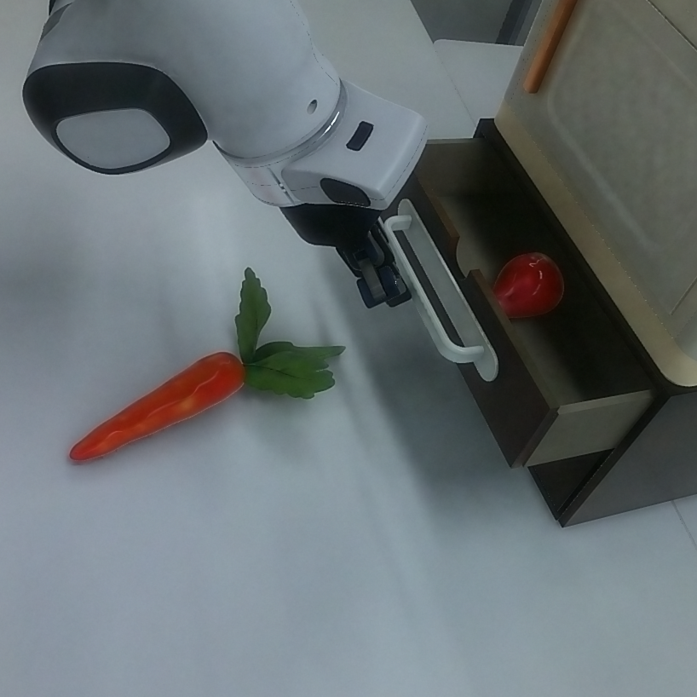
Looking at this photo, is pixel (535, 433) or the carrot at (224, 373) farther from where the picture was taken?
the carrot at (224, 373)
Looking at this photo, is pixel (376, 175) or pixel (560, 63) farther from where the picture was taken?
pixel (560, 63)
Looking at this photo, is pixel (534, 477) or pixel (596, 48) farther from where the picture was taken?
pixel (534, 477)
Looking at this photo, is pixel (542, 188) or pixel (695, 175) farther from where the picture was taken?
pixel (542, 188)
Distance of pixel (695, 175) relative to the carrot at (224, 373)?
about 42.6 cm
